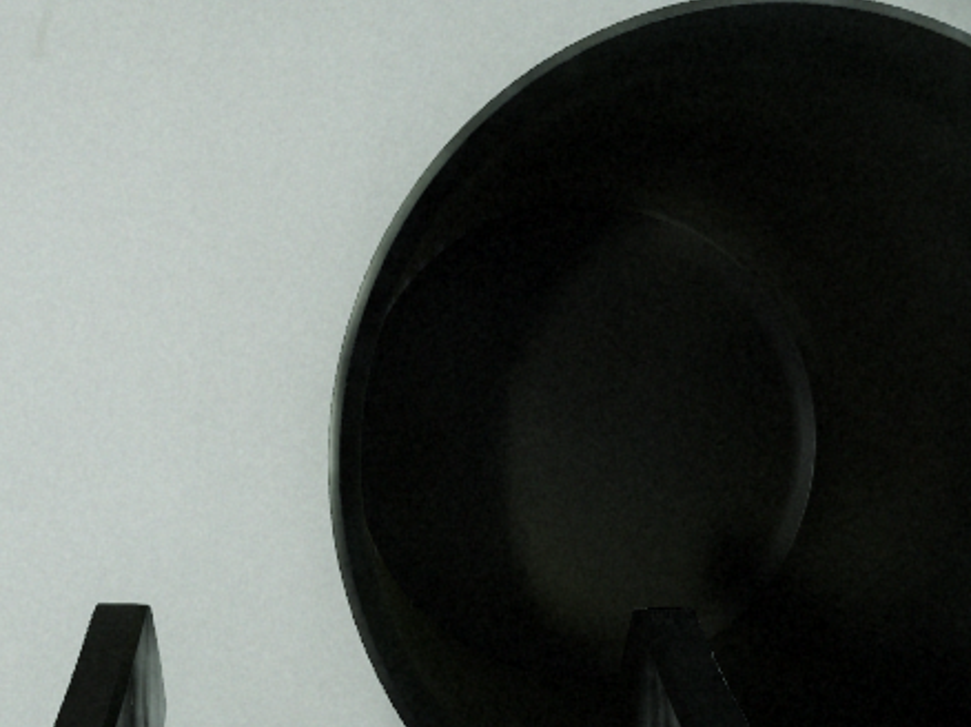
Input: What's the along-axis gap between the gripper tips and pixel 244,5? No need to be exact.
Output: 0.19 meters
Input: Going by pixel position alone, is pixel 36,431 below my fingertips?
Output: no
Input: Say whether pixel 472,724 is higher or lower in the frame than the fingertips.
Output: lower
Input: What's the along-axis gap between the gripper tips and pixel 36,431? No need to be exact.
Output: 0.13 meters
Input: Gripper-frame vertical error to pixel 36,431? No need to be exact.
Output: down: 0.04 meters
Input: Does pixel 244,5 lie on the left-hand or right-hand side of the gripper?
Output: left
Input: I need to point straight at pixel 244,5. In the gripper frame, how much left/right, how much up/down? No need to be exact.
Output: left: 0.04 meters, up: 0.06 meters
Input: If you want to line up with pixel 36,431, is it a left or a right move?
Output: left
